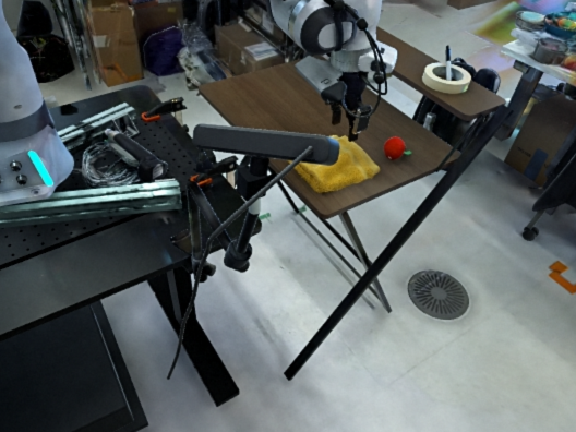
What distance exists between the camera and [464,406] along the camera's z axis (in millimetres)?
1460

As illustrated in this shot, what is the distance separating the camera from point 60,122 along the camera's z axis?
1073 mm

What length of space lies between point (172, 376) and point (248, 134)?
116.4 centimetres

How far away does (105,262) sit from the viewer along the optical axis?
0.797 meters

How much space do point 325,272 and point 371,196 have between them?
0.783 meters

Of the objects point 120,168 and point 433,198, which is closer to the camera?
point 120,168

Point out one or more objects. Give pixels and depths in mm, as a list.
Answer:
- white tape roll (434, 71): 1213 mm

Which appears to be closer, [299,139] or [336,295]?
[299,139]

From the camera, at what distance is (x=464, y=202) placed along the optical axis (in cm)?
216.1

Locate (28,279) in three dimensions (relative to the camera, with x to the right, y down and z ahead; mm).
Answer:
(-440, 108, 759)

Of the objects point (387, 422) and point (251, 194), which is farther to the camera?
point (387, 422)

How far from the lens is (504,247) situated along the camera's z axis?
1.976 m

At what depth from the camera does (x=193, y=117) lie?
2.497 metres

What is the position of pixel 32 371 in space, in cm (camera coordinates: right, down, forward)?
(-66.5, 40.4, 115.3)

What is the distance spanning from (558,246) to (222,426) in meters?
1.578

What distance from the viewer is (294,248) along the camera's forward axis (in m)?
1.881

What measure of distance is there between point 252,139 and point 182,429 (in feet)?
3.708

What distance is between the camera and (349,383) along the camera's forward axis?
148.2 centimetres
